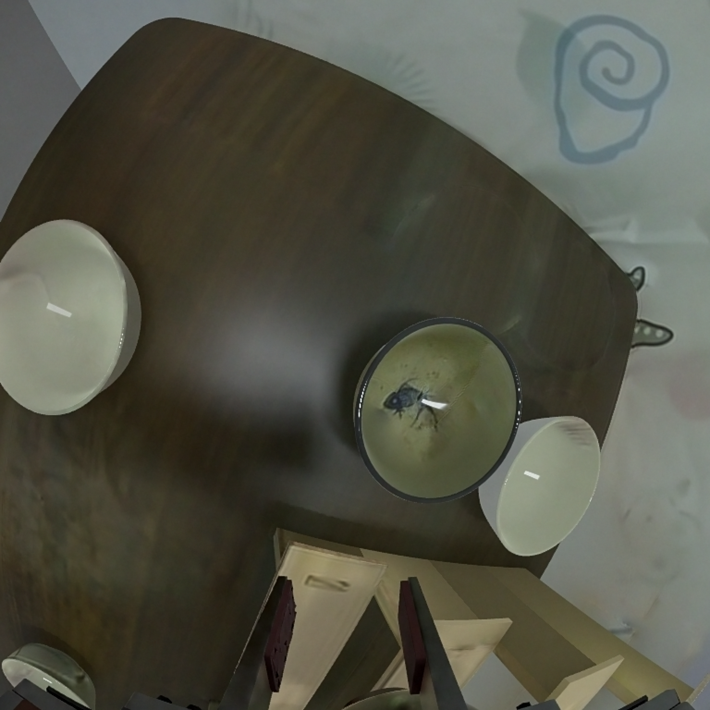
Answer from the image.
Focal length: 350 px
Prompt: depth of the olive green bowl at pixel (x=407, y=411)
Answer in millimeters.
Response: Around 244 millimeters

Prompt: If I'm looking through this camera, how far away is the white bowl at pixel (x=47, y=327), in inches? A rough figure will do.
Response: Around 7 inches

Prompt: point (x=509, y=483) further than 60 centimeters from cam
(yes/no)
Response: No

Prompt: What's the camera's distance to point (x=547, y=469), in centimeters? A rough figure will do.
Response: Around 27 centimeters

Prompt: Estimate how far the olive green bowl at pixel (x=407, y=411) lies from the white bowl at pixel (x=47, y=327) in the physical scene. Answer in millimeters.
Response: Around 261 millimeters

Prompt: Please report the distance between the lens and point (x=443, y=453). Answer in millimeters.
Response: Around 240 millimeters

